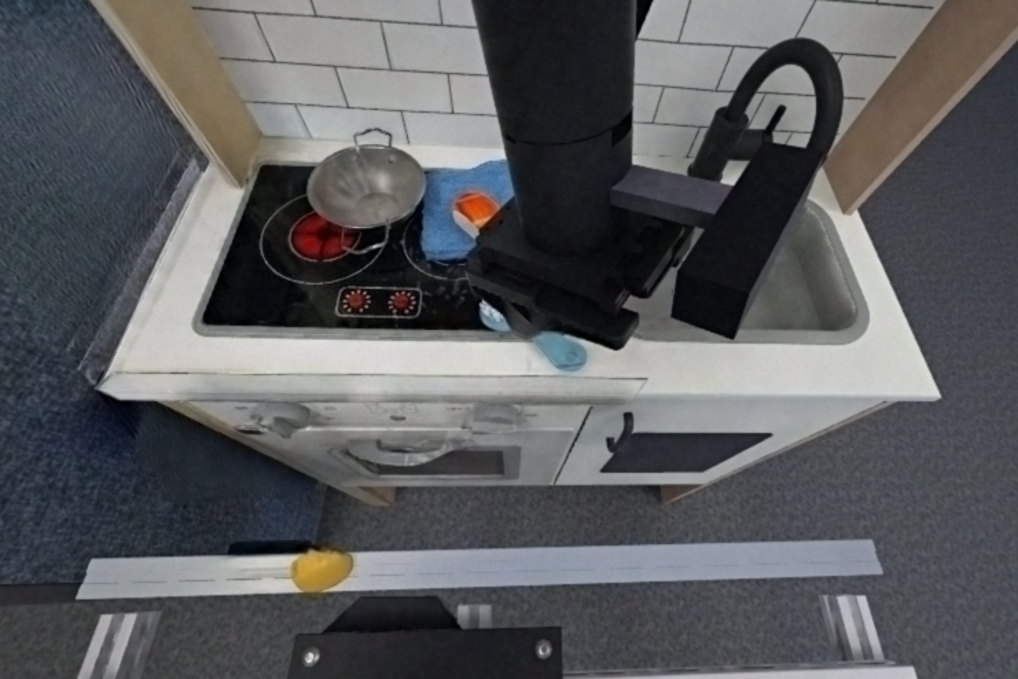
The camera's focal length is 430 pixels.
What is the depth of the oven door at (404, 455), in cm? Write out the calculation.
True size: about 33.0 cm
Endpoints: (288, 455), (561, 457)
Apparent size = sqrt((561 - 288)^2 + (457 - 455)^2) = 273 px
Depth = focal length * true size / apparent size = 430 * 33.0 / 273 = 52.0 cm
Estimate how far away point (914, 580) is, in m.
0.939
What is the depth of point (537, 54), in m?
0.141
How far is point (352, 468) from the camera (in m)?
0.575
